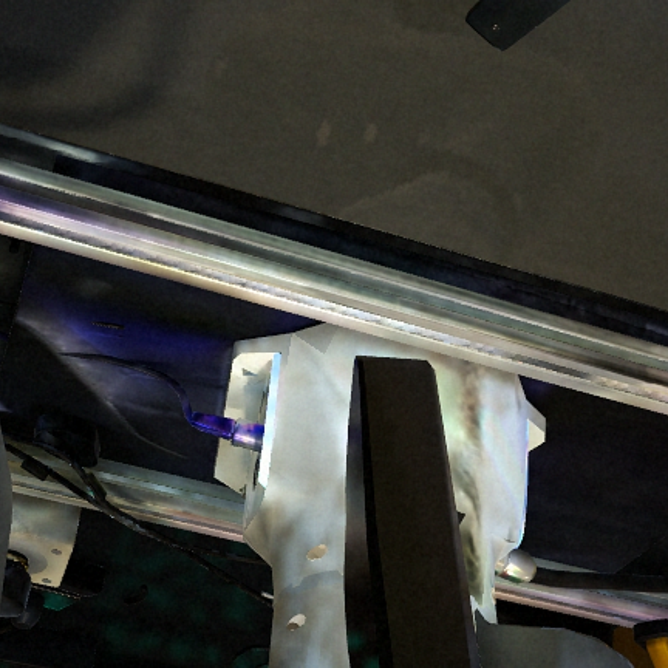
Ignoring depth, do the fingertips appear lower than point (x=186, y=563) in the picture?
No.
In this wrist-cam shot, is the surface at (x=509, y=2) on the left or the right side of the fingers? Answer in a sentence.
The surface at (x=509, y=2) is positioned to the gripper's right.
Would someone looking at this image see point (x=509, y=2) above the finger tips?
Yes.
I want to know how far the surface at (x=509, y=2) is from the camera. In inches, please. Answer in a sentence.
The range from the camera to the surface at (x=509, y=2) is 12.5 inches.
